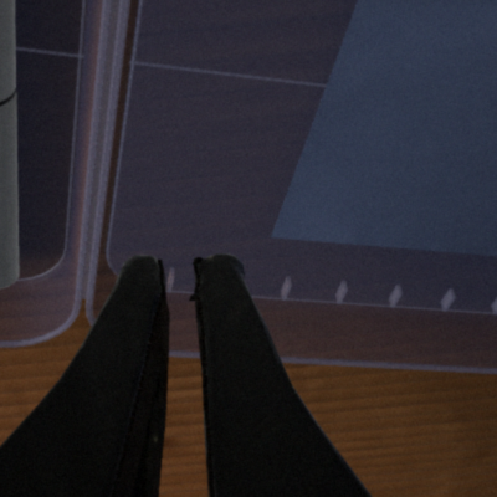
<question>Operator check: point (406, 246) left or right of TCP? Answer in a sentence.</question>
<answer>Aligning the TCP with point (406, 246) requires a shift to the right.</answer>
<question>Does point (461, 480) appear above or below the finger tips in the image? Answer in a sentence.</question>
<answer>Point (461, 480) appears below the finger tips in the image.</answer>
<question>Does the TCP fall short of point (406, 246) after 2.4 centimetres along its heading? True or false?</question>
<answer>true</answer>
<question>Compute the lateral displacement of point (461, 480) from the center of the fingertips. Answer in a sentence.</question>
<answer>To be in line with point (461, 480), the fingertips should slide 9.7 centimetres to the right.</answer>
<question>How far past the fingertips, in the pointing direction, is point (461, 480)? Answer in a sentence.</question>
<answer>Counting only the direction the gripper points, point (461, 480) is ahead of the jaw tips by 7.1 centimetres.</answer>
